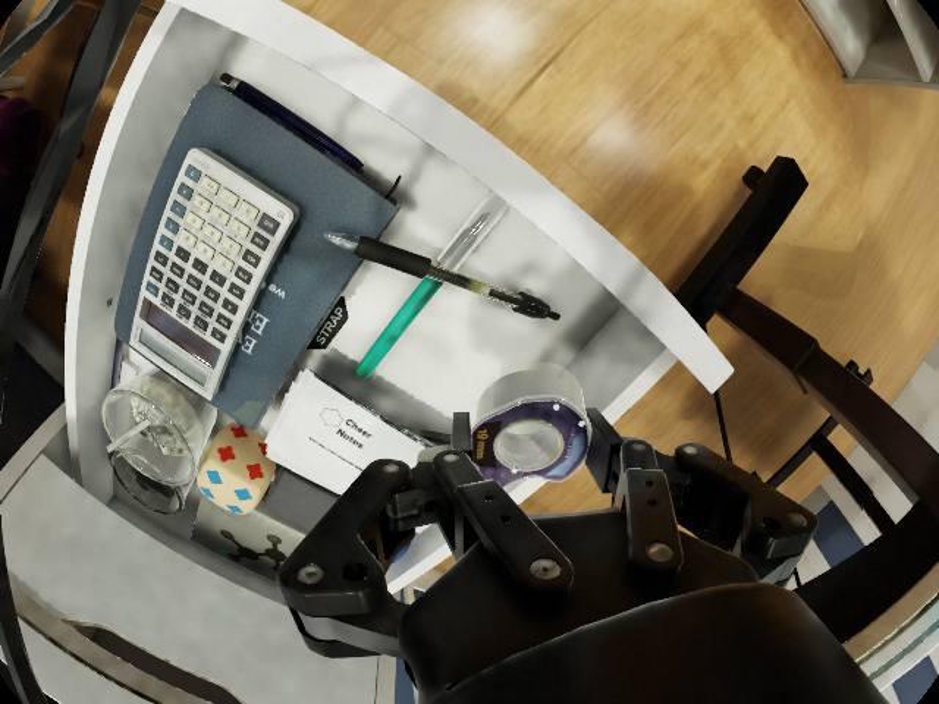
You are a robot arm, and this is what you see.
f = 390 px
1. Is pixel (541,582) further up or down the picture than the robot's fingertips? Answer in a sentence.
In the picture, pixel (541,582) appears further down.
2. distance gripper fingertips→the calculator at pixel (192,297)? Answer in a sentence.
The straight-line distance between the gripper tips and the calculator at pixel (192,297) is 19 cm.
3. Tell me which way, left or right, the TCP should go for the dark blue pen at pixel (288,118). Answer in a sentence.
Compared with the jaws, the dark blue pen at pixel (288,118) is off to the left.
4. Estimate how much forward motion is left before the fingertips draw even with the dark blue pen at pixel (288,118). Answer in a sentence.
Along where the gripper points, the separation between its tips and the dark blue pen at pixel (288,118) is 4 cm.
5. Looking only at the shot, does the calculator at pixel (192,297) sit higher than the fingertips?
Yes.
